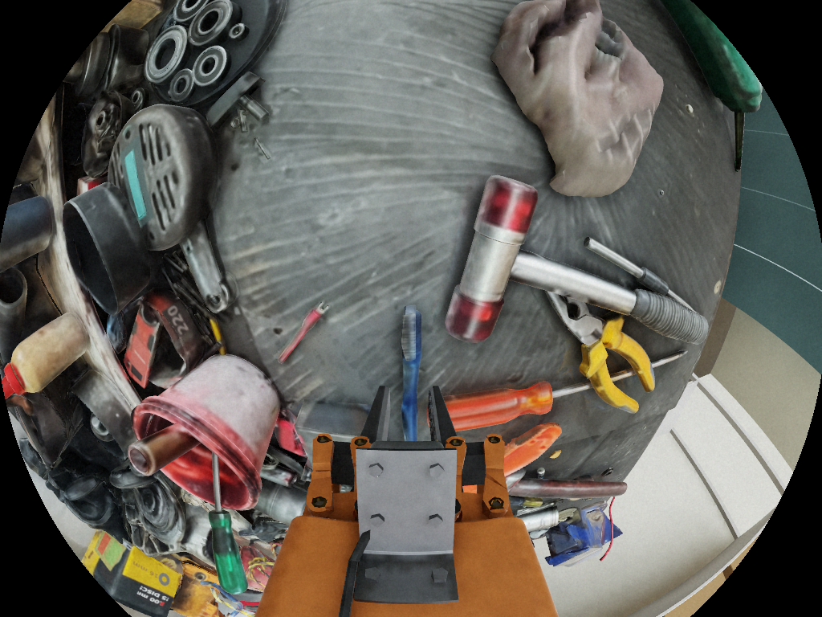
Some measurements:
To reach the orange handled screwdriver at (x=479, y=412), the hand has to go right.
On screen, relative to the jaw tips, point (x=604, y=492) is lower.
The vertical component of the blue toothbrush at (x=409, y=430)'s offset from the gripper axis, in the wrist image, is 47 millimeters down.
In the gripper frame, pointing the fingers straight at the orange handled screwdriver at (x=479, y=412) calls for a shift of 55 millimeters right and 17 millimeters down.
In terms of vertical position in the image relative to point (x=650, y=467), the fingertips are further up.
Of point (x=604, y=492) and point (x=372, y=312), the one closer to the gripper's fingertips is point (x=372, y=312).
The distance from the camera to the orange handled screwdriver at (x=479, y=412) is 209 millimeters.
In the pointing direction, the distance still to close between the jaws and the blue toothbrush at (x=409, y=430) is 27 millimeters.
